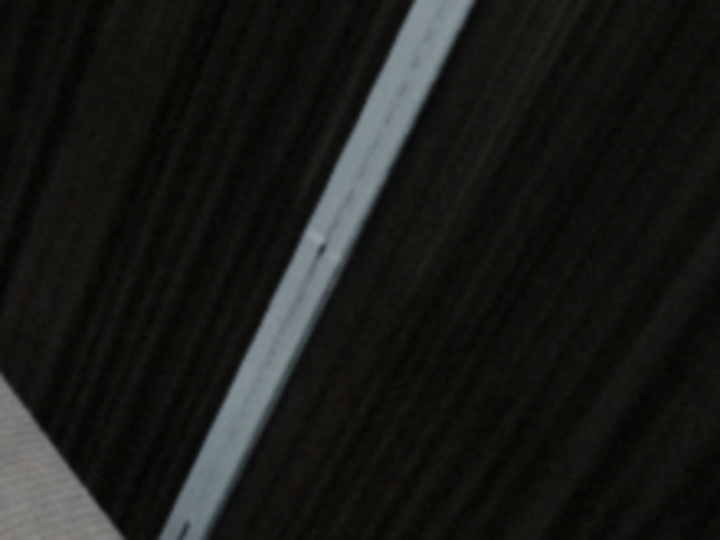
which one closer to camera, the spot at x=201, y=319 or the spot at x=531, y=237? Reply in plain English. Looking at the spot at x=201, y=319 and the spot at x=531, y=237, the camera sits closer to the spot at x=531, y=237.
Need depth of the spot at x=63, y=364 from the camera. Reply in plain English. The spot at x=63, y=364 appears at a camera distance of 130.2 cm.
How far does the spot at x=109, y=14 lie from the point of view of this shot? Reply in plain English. The spot at x=109, y=14 has a depth from the camera of 117.4 cm.
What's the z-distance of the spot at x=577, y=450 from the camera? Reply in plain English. The spot at x=577, y=450 sits 96.0 cm from the camera.
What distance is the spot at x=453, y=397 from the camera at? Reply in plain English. The photo places the spot at x=453, y=397 at a depth of 103.3 cm.
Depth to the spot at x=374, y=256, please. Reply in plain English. The range from the camera to the spot at x=374, y=256 is 108.0 cm.
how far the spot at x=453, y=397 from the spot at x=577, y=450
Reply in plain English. Measured point to point, the spot at x=453, y=397 and the spot at x=577, y=450 are 12.9 cm apart.
